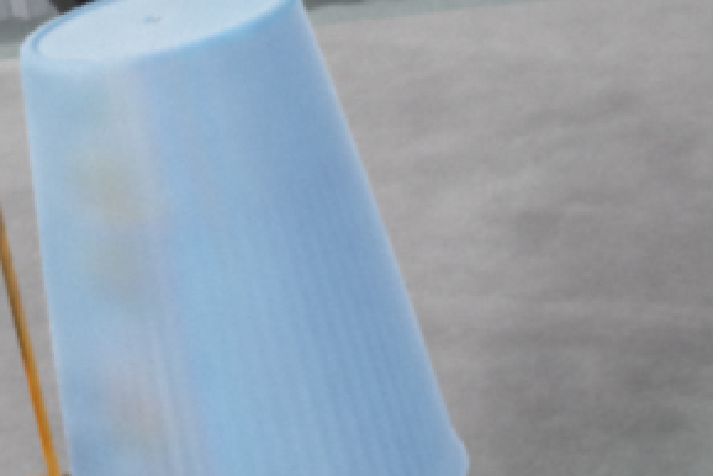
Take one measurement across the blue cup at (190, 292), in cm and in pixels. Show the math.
Real span: about 7.0 cm
Edges: (52, 339), (384, 228)
Apparent span = sqrt((384 - 52)^2 + (339 - 228)^2) = 350 px
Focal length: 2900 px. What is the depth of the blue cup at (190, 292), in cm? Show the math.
Distance = focal length * real span / apparent span = 2900 * 7.0 / 350 = 58.0 cm
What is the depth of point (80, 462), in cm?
58.9
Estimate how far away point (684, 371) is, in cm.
75.9
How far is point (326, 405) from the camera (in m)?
0.56
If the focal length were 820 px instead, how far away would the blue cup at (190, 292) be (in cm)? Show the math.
Distance = focal length * real span / apparent span = 820 * 7.0 / 350 = 16.4 cm
